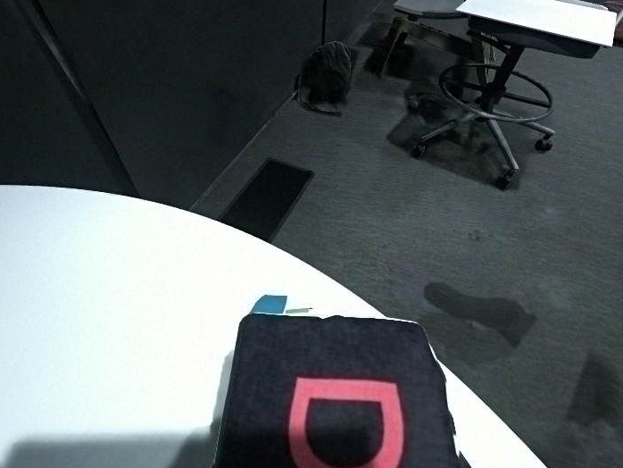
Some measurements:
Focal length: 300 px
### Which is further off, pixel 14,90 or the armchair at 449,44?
The armchair at 449,44

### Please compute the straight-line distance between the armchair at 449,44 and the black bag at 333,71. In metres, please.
0.646 metres

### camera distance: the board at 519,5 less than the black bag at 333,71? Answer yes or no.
Yes

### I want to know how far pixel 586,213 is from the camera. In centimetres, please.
126.1 centimetres

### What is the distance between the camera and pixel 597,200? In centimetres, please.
130.8 centimetres

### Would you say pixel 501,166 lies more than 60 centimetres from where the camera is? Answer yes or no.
Yes

